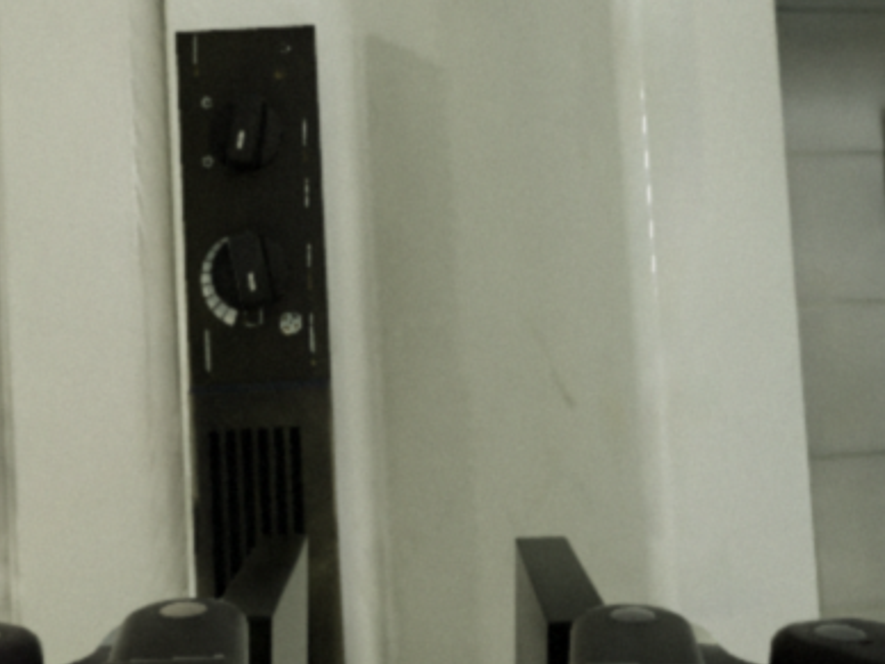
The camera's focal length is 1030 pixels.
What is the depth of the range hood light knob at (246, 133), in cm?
37.6
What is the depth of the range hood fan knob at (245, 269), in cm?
36.6
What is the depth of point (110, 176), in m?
0.378
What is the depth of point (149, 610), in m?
0.101
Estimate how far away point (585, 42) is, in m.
0.256
